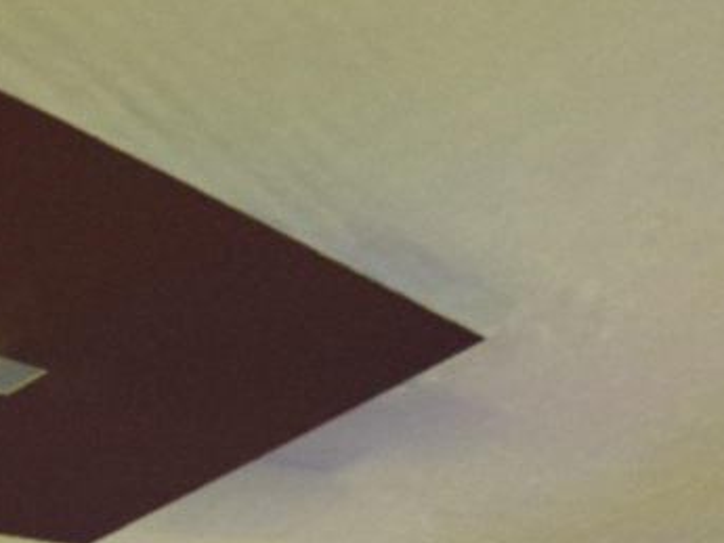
- range to the point at (185, 242): 169 mm
- distance camera to the point at (36, 520): 230 mm
- the point at (259, 340) range from camera: 197 mm
- camera range to the point at (158, 420): 210 mm
- the point at (122, 493) camera distance: 231 mm
- measured depth of the point at (387, 300): 197 mm
- distance camera to the point at (22, 340): 178 mm
